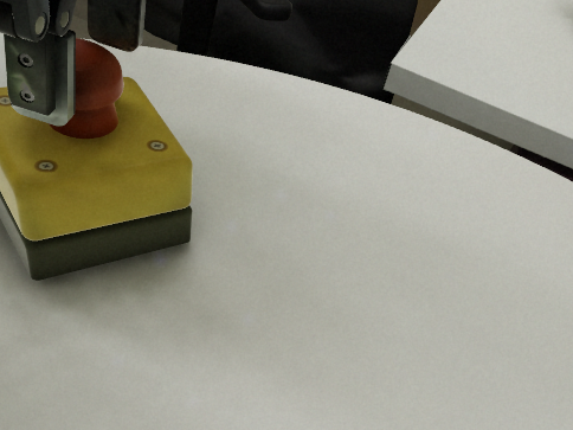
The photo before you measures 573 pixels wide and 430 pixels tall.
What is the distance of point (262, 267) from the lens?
331mm

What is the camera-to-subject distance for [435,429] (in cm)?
27.8

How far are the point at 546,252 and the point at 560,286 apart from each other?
27mm

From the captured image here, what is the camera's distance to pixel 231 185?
1.226 ft

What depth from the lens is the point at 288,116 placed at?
438mm

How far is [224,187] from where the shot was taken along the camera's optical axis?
0.37 metres

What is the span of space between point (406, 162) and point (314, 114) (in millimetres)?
71

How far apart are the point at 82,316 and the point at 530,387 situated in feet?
0.67

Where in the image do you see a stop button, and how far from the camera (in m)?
(123,210), 0.297 m

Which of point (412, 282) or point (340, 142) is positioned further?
point (340, 142)

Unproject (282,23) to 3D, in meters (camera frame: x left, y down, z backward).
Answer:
(0.004, -0.324, -1.141)

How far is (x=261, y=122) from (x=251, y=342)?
0.17 metres

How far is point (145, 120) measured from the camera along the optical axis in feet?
1.02

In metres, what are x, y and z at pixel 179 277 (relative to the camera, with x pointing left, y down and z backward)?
(0.048, 0.029, -0.316)

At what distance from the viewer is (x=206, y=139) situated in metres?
0.40

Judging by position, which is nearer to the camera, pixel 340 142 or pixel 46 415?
pixel 46 415

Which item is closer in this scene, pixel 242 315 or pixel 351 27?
pixel 242 315

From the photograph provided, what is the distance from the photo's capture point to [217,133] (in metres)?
0.41
